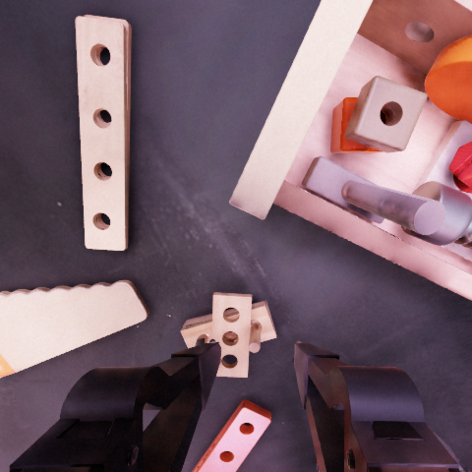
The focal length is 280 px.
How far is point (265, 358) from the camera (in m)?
0.242
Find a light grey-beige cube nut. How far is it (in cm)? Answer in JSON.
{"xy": [394, 133], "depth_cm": 14.2}
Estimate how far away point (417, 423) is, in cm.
7.1
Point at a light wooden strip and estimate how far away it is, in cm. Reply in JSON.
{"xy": [107, 90], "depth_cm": 18.2}
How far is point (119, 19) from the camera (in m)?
0.177
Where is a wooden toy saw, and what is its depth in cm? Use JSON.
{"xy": [26, 340], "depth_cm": 22.6}
